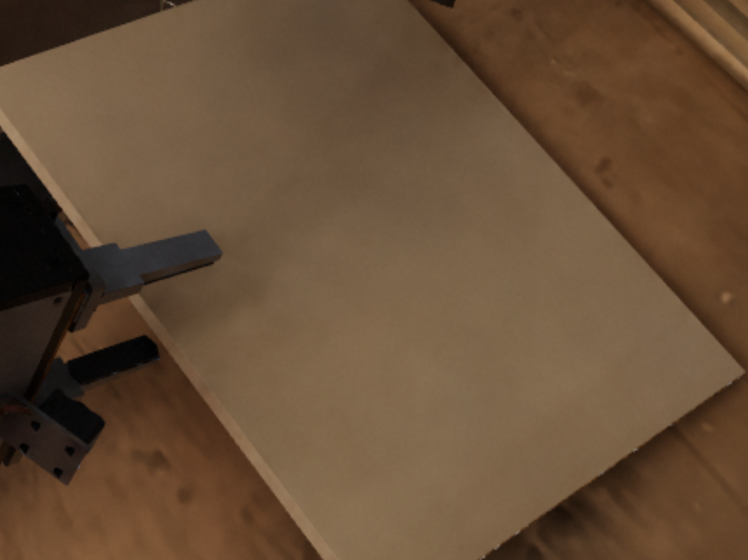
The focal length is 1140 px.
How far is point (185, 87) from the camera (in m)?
0.566
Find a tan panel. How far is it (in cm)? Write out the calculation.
Position in the image: (494, 324)
Opposite edges: (188, 1), (561, 502)
Apparent span = √((561 - 188)² + (502 - 1)²) = 625 px
Real span ≈ 31.7 cm
Depth = focal length · real span / apparent span = 1140 · 31.7 / 625 = 57.8 cm
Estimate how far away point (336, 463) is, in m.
0.488
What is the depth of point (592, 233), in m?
0.584
